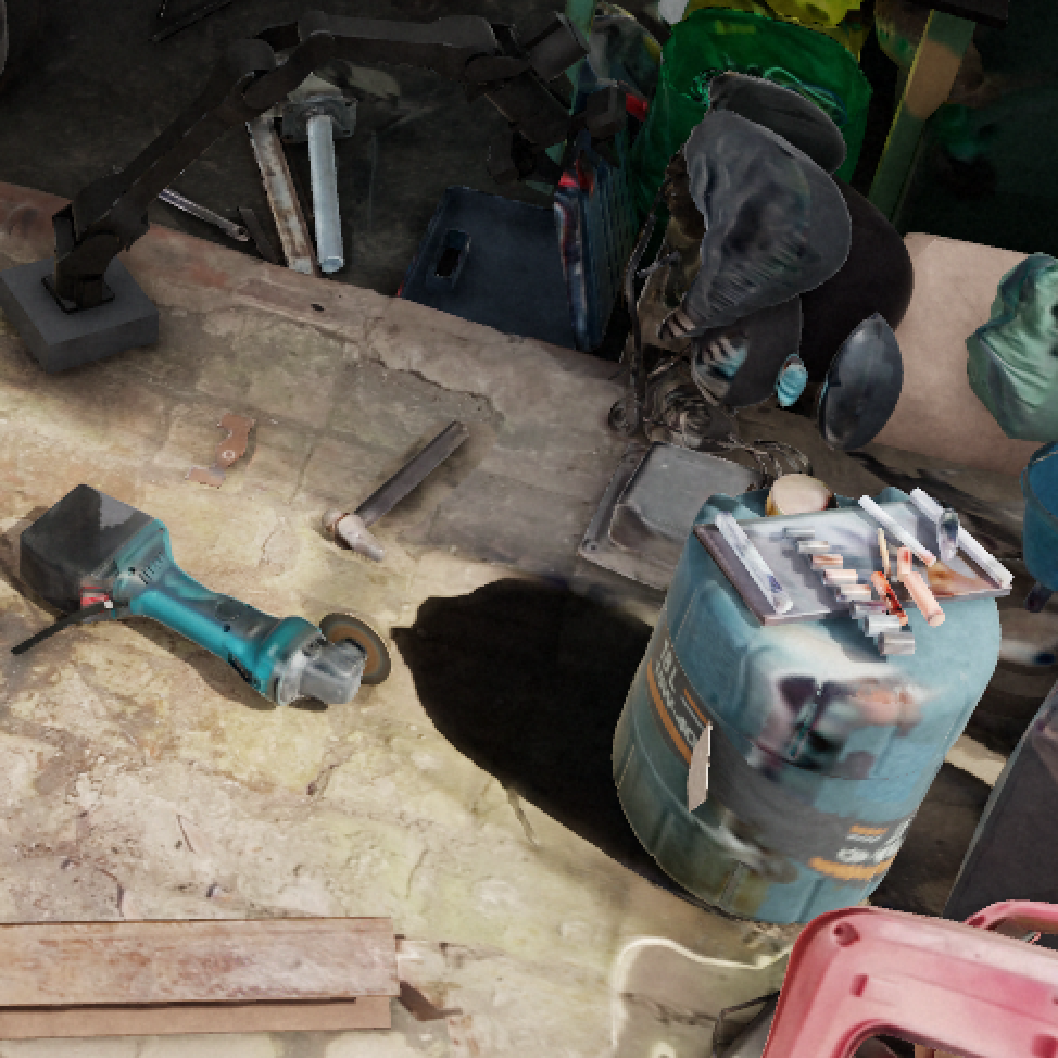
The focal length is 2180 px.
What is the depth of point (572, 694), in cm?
232.5
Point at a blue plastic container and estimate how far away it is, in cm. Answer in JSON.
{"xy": [813, 763], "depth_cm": 196.2}
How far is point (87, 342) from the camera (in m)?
2.537
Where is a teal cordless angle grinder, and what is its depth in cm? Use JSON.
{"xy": [66, 546], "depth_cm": 225.1}
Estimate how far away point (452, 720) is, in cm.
227.4
